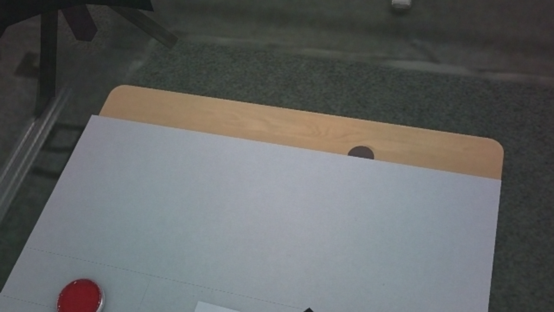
Is the gap between the camera and the spot at pixel column 79, row 296 smaller than 58 cm?
=> no
Estimate the distance between the camera and the spot at pixel column 80, row 284.
=> Relative to the camera, the spot at pixel column 80, row 284 sits at a depth of 112.0 cm.
I want to know how far the spot at pixel column 74, row 281 is from the camera.
=> Seen from the camera, the spot at pixel column 74, row 281 lies at a depth of 112.0 cm.
Need depth of the spot at pixel column 209, row 304 from the camera.
=> Looking through the camera, the spot at pixel column 209, row 304 is about 108.4 cm away.
I want to know how far the spot at pixel column 99, row 298 is from the camera.
=> From the look of it, the spot at pixel column 99, row 298 is 109.7 cm from the camera.
I'd like the distance from the camera to the spot at pixel column 85, row 286.
=> Looking through the camera, the spot at pixel column 85, row 286 is about 111.7 cm away.
If I'm looking through this camera, how far away is the spot at pixel column 95, row 292?
=> Along the camera's viewing axis, the spot at pixel column 95, row 292 is 110.8 cm out.
I'd like to know the distance between the spot at pixel column 80, row 284 and the spot at pixel column 95, row 292.
=> The spot at pixel column 80, row 284 and the spot at pixel column 95, row 292 are 3.3 cm apart.
